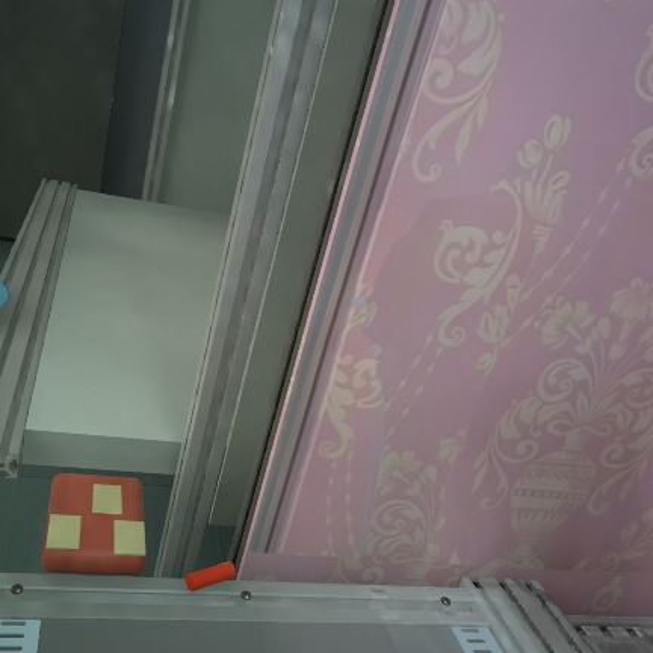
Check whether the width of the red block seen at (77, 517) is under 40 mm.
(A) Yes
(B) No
(B) No
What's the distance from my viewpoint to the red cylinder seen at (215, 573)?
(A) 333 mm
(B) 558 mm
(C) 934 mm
(B) 558 mm
